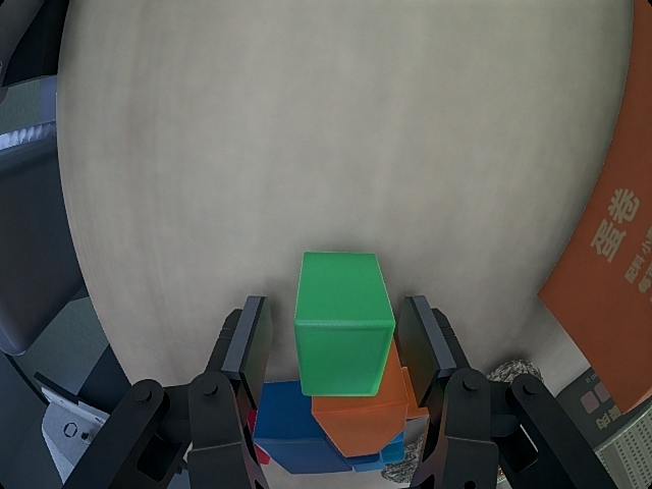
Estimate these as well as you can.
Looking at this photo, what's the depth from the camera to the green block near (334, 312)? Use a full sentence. The camera sees the green block near (334, 312) at a depth of 76 millimeters.
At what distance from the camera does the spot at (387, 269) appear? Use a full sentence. By my estimate, the spot at (387, 269) is 111 millimeters from the camera.
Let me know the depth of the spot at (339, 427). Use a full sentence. The spot at (339, 427) appears at a camera distance of 103 millimeters.
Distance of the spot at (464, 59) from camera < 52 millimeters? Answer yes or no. No
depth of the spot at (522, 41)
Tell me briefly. The depth of the spot at (522, 41) is 66 millimeters.
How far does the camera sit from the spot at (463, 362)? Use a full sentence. The spot at (463, 362) appears at a camera distance of 73 millimeters.
